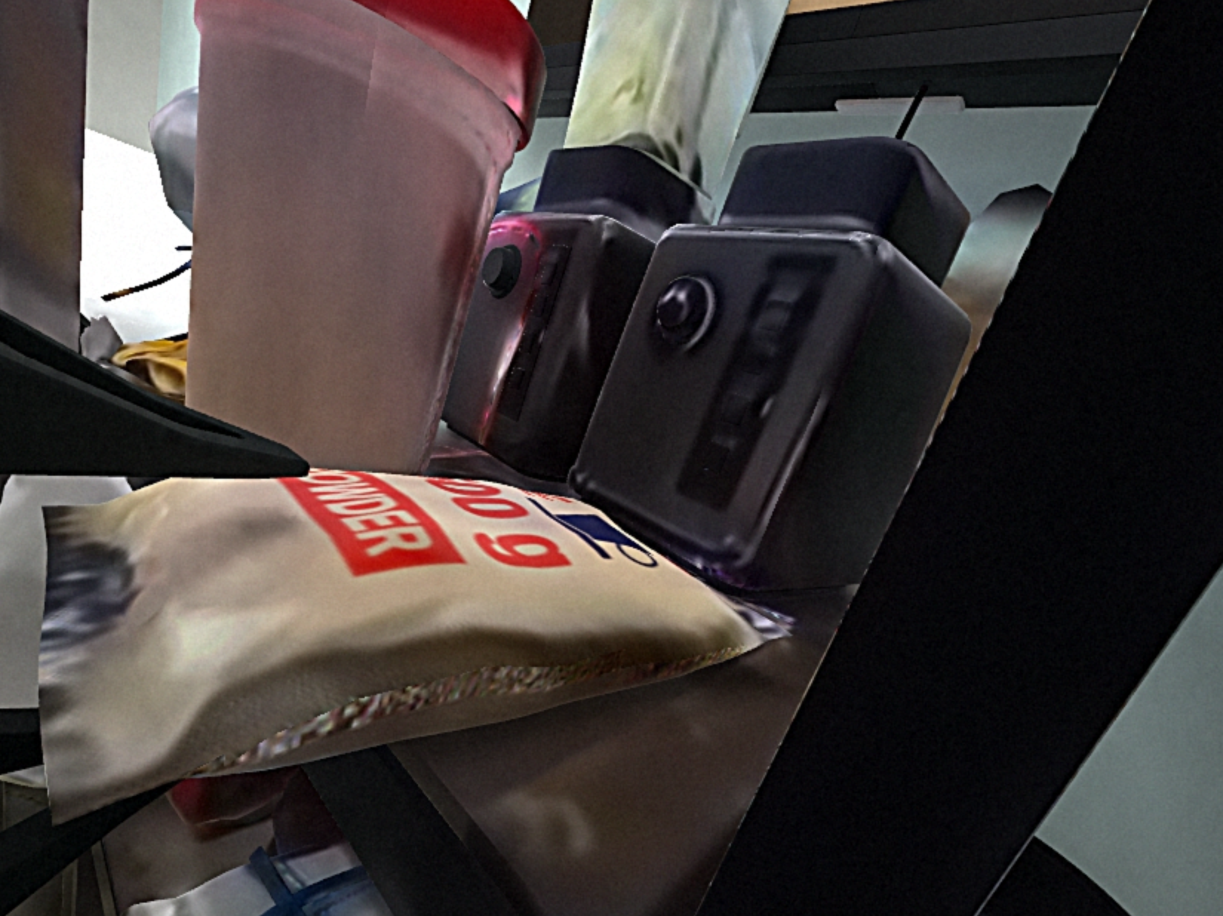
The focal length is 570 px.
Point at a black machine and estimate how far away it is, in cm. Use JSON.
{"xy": [784, 335], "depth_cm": 31.7}
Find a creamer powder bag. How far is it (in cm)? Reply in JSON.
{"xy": [346, 629], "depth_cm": 12.8}
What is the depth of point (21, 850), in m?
0.118
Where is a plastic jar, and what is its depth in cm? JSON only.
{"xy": [292, 332], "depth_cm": 27.2}
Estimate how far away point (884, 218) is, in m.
0.318
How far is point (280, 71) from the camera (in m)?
0.236
